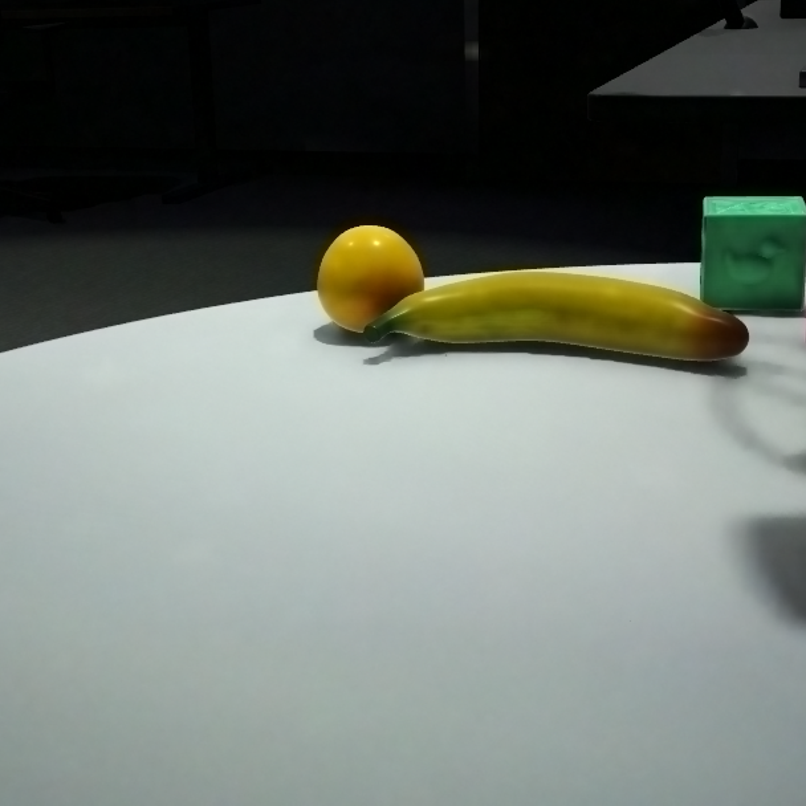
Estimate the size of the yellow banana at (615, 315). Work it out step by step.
Real size: about 17.0 cm
Edges: (397, 303), (744, 323)
Apparent size = sqrt((744 - 397)^2 + (323 - 303)^2) = 348 px
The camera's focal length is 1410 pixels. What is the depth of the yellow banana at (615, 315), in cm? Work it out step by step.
Depth = focal length * real size / apparent size = 1410 * 17.0 / 348 = 68.9 cm
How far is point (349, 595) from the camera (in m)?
0.465
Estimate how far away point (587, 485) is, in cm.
54.5
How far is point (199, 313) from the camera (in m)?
0.827
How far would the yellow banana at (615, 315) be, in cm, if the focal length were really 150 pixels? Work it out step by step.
Depth = focal length * real size / apparent size = 150 * 17.0 / 348 = 7.3 cm
